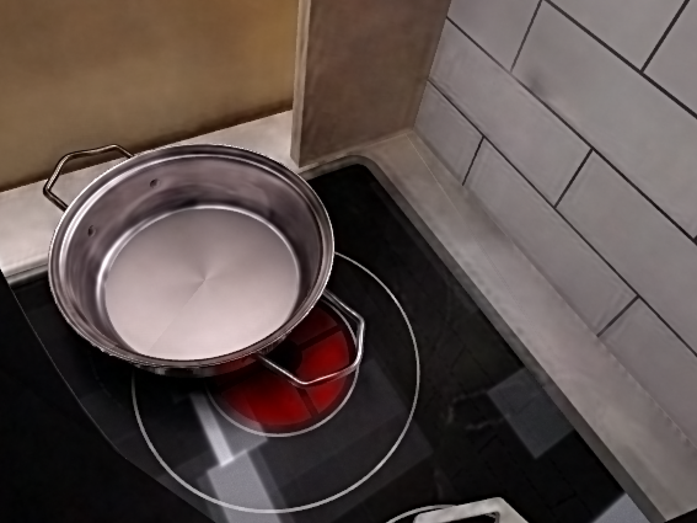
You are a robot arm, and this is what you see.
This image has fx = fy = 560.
What width must the gripper clear to close on the silver container at (230, 223)? Answer in inches.
3.8
